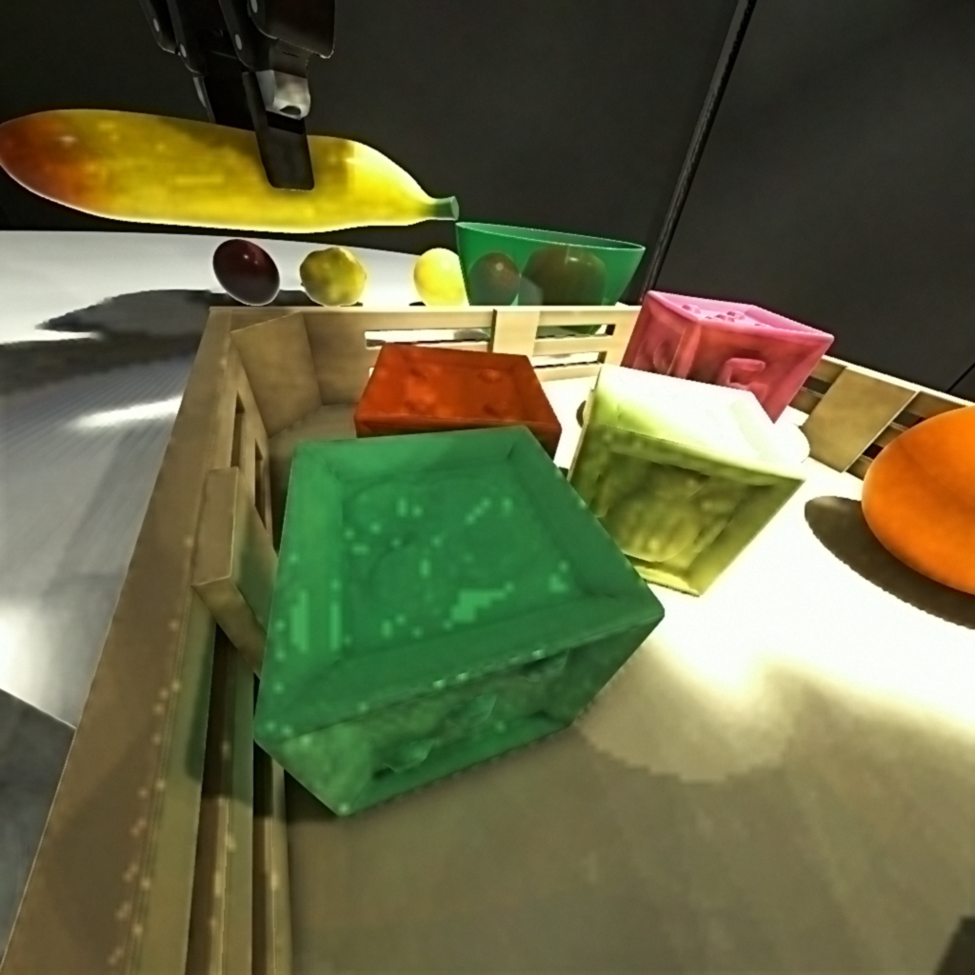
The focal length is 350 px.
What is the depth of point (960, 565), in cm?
11.6
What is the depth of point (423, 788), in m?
0.073
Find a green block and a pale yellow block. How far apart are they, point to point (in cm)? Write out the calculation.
Green block: at (393, 569), depth ≈ 5.4 cm
Pale yellow block: at (703, 499), depth ≈ 9.9 cm
Difference in the image plane ≈ 7.6 cm
Depth difference = 9.9 - 5.4 = 4.5 cm
Straight-line distance = √(difference in the image plane² + depth difference²) = √(7.6² + 4.5²) = 8.8 cm
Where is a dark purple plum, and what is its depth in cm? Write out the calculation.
Pixel: (253, 280)
Edges: (226, 292), (266, 252)
Apparent size = √((266 - 226)² + (292 - 252)²) = 57 px
Physical size ≈ 5.0 cm
Distance from the camera = focal length × physical size / apparent size = 350 × 5.0 / 57 = 30.7 cm
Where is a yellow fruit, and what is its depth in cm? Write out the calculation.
Pixel: (328, 271)
Edges: (301, 279), (366, 273)
Apparent size = √((366 - 301)² + (279 - 273)²) = 65 px
Physical size ≈ 6.0 cm
Distance from the camera = focal length × physical size / apparent size = 350 × 6.0 / 65 = 32.3 cm
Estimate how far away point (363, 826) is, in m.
0.068
